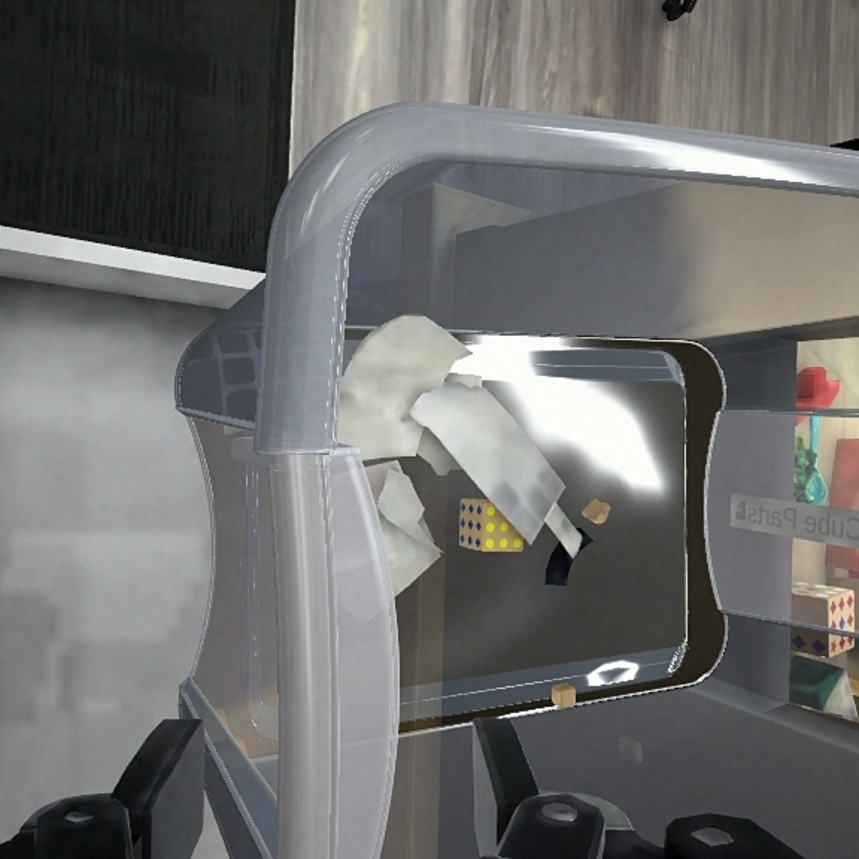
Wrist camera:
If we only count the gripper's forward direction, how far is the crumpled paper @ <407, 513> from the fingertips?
0.339 m.
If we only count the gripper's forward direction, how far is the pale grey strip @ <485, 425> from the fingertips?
0.354 m.
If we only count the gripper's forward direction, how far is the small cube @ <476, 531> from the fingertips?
0.340 m.
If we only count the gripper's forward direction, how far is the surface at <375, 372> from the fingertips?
0.326 m.
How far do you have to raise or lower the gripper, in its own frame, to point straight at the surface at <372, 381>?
0.085 m up.
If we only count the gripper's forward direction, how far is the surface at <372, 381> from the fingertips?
0.328 m.
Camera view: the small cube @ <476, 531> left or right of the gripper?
Right.
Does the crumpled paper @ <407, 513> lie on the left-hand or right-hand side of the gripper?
Right.
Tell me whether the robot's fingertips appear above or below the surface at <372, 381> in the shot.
Below.
